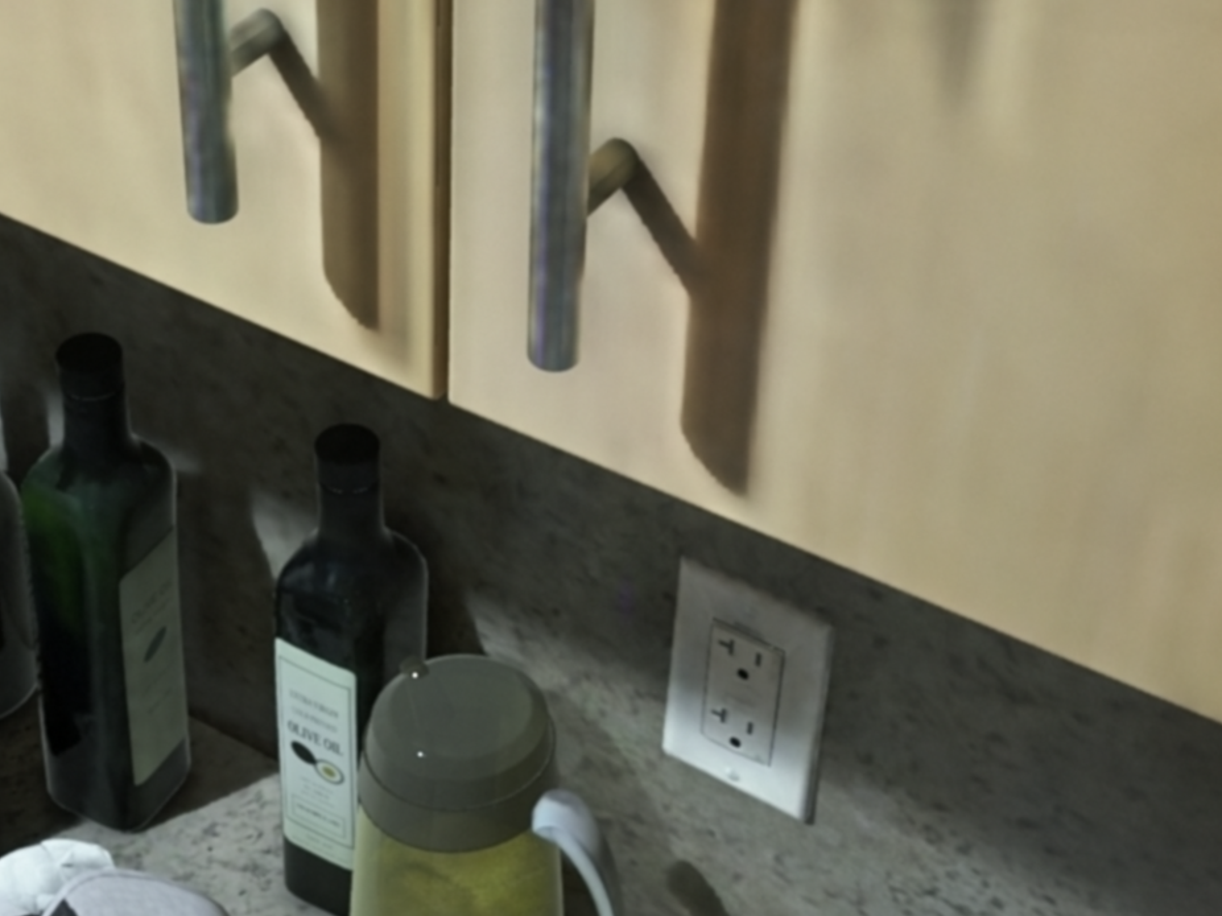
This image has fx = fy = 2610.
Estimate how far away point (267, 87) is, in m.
0.600
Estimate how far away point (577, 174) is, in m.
0.526
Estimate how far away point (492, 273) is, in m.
0.592
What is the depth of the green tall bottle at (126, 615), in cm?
118.2
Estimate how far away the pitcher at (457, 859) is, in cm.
116.4
